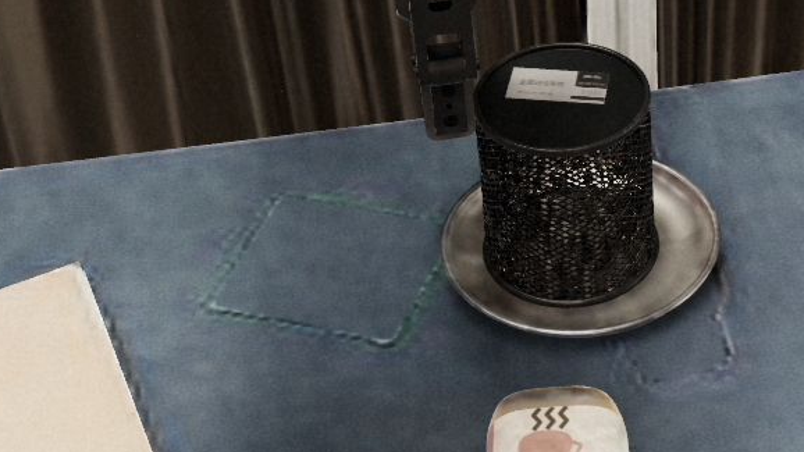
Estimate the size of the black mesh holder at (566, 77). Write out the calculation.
Real size ≈ 12.8 cm
Edges: (558, 41), (574, 308)
Size in pixels = √((574 − 558)² + (308 − 41)²) = 267 px
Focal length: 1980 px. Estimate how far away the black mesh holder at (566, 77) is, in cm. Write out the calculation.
Distance from the camera = focal length × real size ÷ size in pixels = 1980 × 12.8 ÷ 267 = 94.9 cm
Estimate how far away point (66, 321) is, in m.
0.961
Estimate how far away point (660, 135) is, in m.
1.052
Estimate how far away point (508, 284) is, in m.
0.966
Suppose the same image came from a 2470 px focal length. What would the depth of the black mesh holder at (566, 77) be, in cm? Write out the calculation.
Distance from the camera = focal length × real size ÷ size in pixels = 2470 × 12.8 ÷ 267 = 118.4 cm
